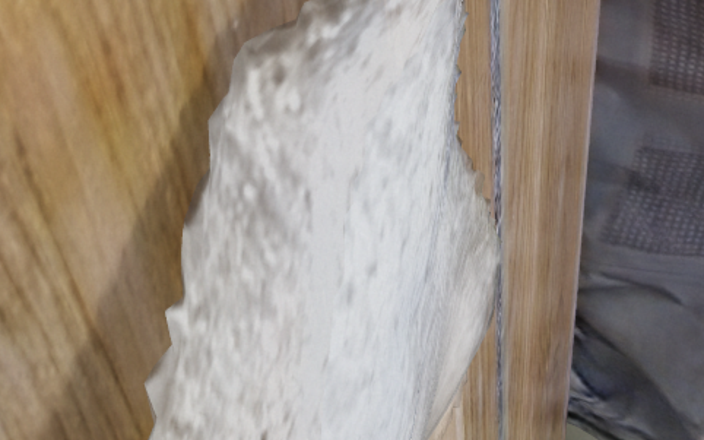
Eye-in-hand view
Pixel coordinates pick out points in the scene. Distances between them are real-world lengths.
| distance point <230, 35> to point <37, 339> | 82 mm. |
| distance point <25, 298> to point <149, 278> | 44 mm. |
| distance point <105, 344> to point <485, 382> | 460 mm. |
